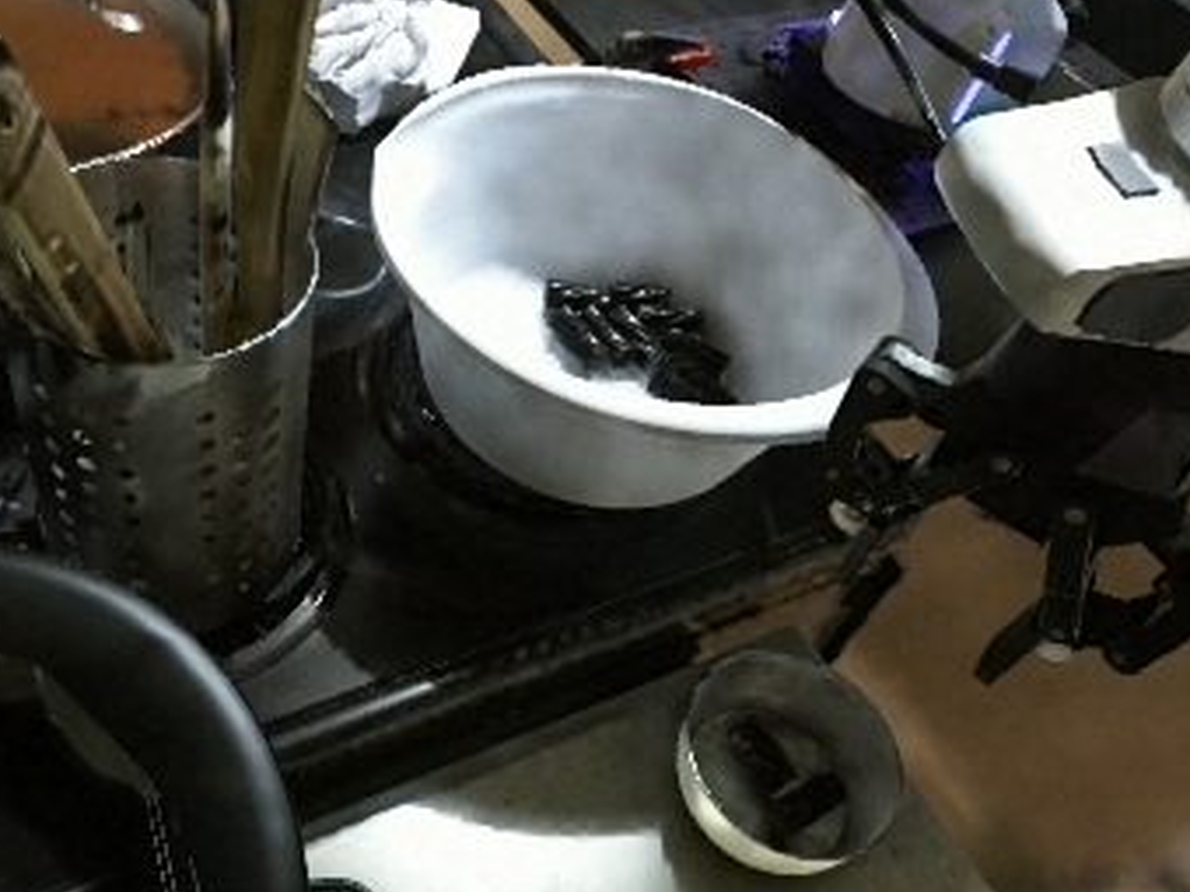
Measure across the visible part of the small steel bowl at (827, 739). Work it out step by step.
Actual size: about 11.5 cm
Opposite edges: (679, 762), (902, 762)
Apparent size = 902 - 679 = 223 px
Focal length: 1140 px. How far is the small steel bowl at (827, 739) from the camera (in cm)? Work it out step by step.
Depth = focal length * actual size / apparent size = 1140 * 11.5 / 223 = 58.8 cm
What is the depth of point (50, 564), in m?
0.22
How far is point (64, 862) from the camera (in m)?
0.21
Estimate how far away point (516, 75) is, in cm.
63.8
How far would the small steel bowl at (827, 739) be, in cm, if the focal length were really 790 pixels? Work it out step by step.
Depth = focal length * actual size / apparent size = 790 * 11.5 / 223 = 40.7 cm
